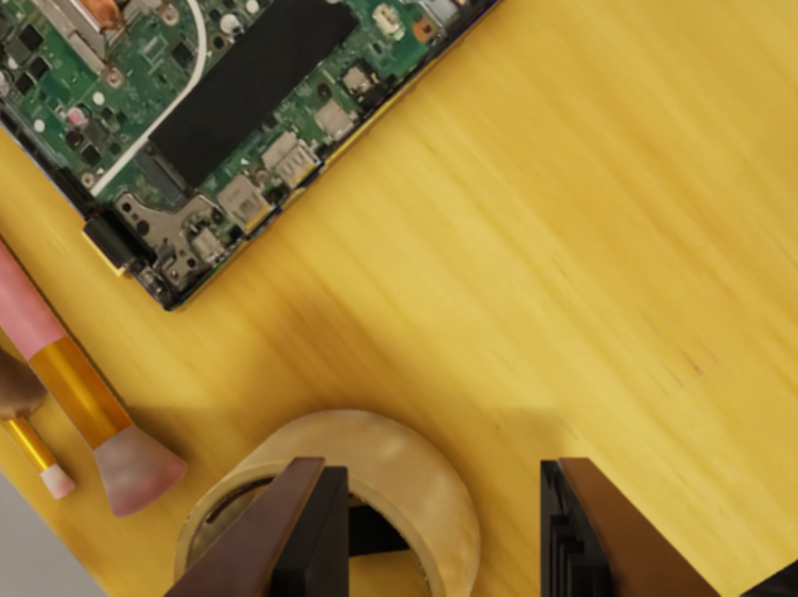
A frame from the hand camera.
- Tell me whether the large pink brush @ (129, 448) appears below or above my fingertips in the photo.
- Above.
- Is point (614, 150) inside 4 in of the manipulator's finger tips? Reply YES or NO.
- NO.
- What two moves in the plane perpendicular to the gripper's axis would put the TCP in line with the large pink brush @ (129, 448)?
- 10.7 cm to the left, then 3.0 cm down.
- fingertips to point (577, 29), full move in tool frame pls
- 4.1 cm to the right, then 10.4 cm up, then 15.0 cm forward.
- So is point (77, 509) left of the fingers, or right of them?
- Left.
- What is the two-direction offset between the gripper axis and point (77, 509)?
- 13.9 cm to the left, then 6.2 cm down.
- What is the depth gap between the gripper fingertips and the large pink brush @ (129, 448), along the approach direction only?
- 17.5 cm.
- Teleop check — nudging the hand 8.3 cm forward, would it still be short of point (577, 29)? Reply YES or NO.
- YES.
